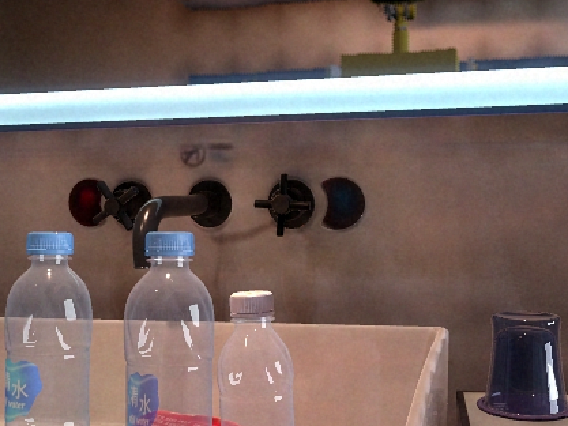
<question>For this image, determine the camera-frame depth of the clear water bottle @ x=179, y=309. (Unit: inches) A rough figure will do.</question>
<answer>approximately 19 in</answer>
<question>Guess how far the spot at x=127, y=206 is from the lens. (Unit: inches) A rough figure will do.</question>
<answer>approximately 34 in</answer>
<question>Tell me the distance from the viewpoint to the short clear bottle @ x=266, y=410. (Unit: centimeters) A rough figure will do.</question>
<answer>approximately 50 cm</answer>
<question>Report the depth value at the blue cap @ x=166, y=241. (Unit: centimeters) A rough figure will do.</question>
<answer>approximately 49 cm</answer>
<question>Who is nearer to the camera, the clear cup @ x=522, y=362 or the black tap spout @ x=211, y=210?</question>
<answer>the clear cup</answer>
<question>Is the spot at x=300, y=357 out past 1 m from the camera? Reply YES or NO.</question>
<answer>NO</answer>
